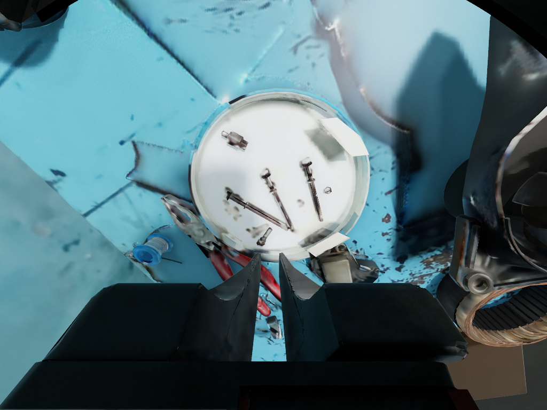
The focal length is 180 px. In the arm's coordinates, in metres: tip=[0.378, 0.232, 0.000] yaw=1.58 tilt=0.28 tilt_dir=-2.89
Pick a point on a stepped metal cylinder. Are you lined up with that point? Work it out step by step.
Stepped metal cylinder: pixel (231, 138)
Going straight down, the gripper lands at: (274, 216)
Error right in the image ≈ -0.037 m
Error up in the image ≈ 0.079 m
Image right, in the arm's axes = (cos(yaw), sin(yaw)) = (cos(1.58), sin(1.58)) = (-0.009, 1.000)
Image up, in the arm's axes = (-sin(yaw), cos(yaw)) = (-1.000, -0.009)
Move = error right × image right + error up × image up = -0.037 × (-0.009, 1.000) + 0.079 × (-1.000, -0.009) = (-0.079, -0.038) m
New position = tip + move = (0.378, 0.232) + (-0.079, -0.038) = (0.299, 0.194) m
Distance to move = √((-0.079)² + (-0.038)²) = 0.088 m
Lined up (within 0.02 m)? 0.088 ≥ 0.02, so no
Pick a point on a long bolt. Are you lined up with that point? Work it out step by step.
Long bolt: pixel (253, 210)
Going straight down, the gripper lands at: (274, 216)
Error right in the image ≈ -0.022 m
Error up in the image ≈ 0.009 m
Image right, in the arm's axes = (cos(yaw), sin(yaw)) = (cos(1.58), sin(1.58)) = (-0.009, 1.000)
Image up, in the arm's axes = (-sin(yaw), cos(yaw)) = (-1.000, -0.009)
Move = error right × image right + error up × image up = -0.022 × (-0.009, 1.000) + 0.009 × (-1.000, -0.009) = (-0.009, -0.022) m
New position = tip + move = (0.378, 0.232) + (-0.009, -0.022) = (0.369, 0.210) m
Distance to move = √((-0.009)² + (-0.022)²) = 0.024 m
Lined up (within 0.02 m)? 0.024 ≥ 0.02, so no
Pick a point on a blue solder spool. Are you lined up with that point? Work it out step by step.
Blue solder spool: pixel (153, 255)
Going straight down, the gripper lands at: (274, 216)
Error right in the image ≈ -0.133 m
Error up in the image ≈ -0.043 m
Image right, in the arm's axes = (cos(yaw), sin(yaw)) = (cos(1.58), sin(1.58)) = (-0.009, 1.000)
Image up, in the arm's axes = (-sin(yaw), cos(yaw)) = (-1.000, -0.009)
Move = error right × image right + error up × image up = -0.133 × (-0.009, 1.000) + (-0.043) × (-1.000, -0.009) = (0.044, -0.133) m
New position = tip + move = (0.378, 0.232) + (0.044, -0.133) = (0.422, 0.099) m
Distance to move = √(0.044² + (-0.133)²) = 0.140 m
Lined up (within 0.02 m)? 0.140 ≥ 0.02, so no
